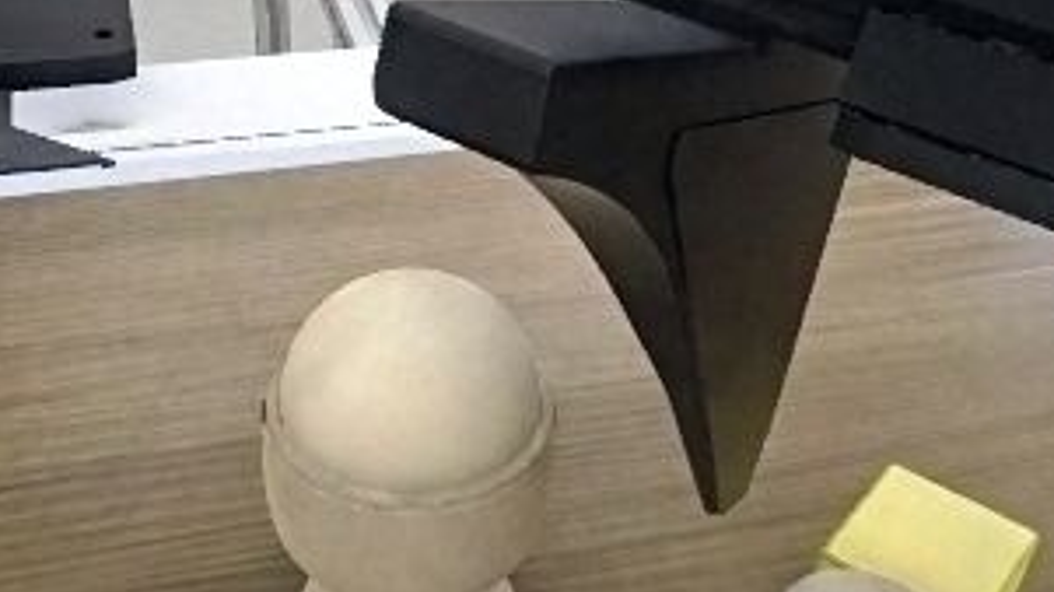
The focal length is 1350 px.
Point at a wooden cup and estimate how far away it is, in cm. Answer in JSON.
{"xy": [414, 572], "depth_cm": 20.8}
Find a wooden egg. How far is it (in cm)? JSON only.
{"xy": [442, 390], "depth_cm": 19.8}
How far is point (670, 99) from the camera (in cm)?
14.3
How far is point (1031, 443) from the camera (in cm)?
30.1
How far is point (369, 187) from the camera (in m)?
0.371
